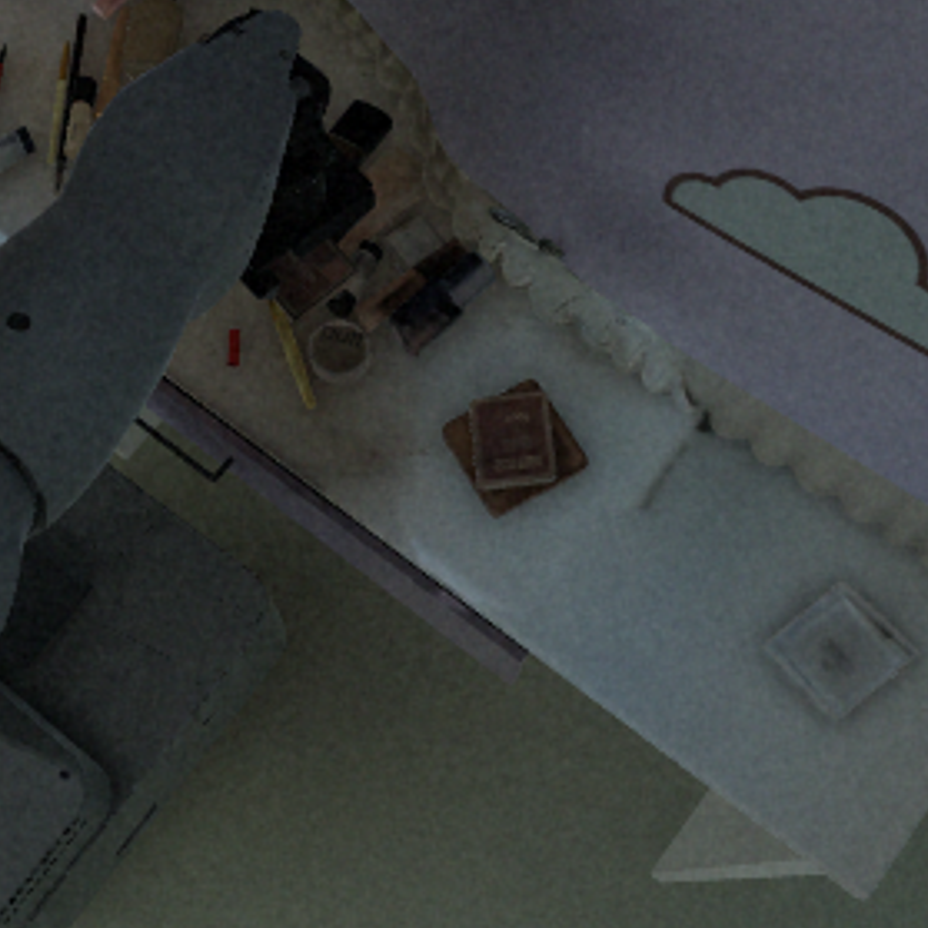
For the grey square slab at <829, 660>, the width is 8.0 cm.
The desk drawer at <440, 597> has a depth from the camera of 91.0 cm.
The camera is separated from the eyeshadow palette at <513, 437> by 90.3 cm.
